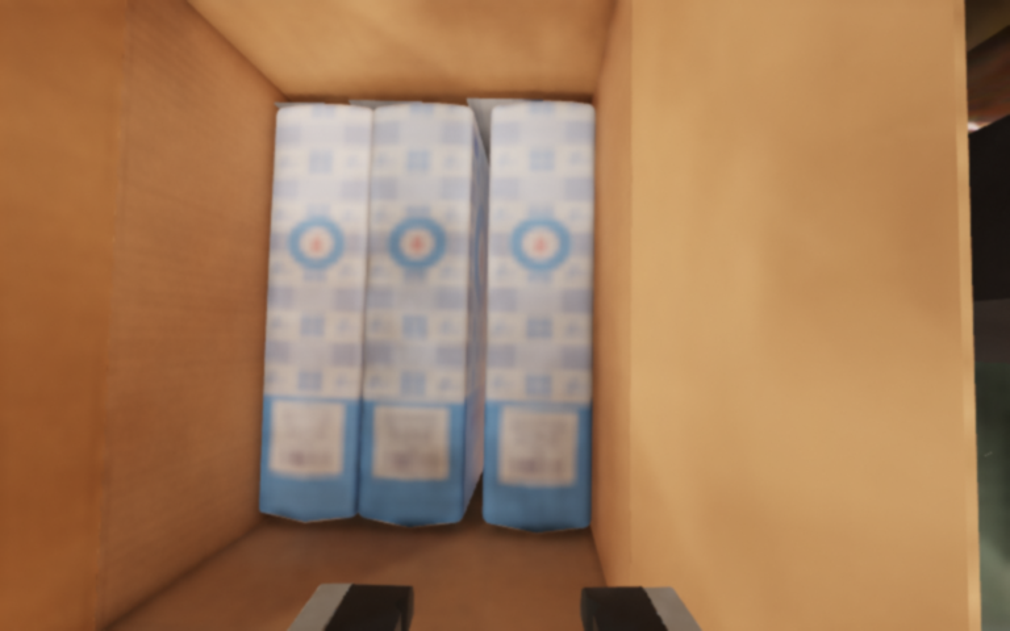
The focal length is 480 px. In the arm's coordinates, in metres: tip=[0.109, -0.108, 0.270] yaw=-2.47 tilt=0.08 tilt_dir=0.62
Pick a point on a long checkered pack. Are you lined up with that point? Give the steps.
Long checkered pack: pixel (531, 418)
Going straight down, the gripper lands at: (529, 396)
Offset right in the picture ≈ 0.002 m
Offset up in the picture ≈ -0.017 m
Picture right, in the arm's axes = (cos(yaw), sin(yaw)) = (cos(-2.47), sin(-2.47)) = (-0.783, -0.622)
Picture up, in the arm's axes = (-sin(yaw), cos(yaw)) = (0.622, -0.783)
Move = offset right · picture right + offset up · picture up = 0.002 · (-0.783, -0.622) + (-0.017) · (0.622, -0.783) = (-0.012, 0.012) m
Target = tip + move = (0.109, -0.108) + (-0.012, 0.012) = (0.097, -0.096) m
Length of the move = √((-0.012)² + 0.012²) = 0.017 m
Lined up (within 0.02 m)? 0.017 < 0.02, so yes
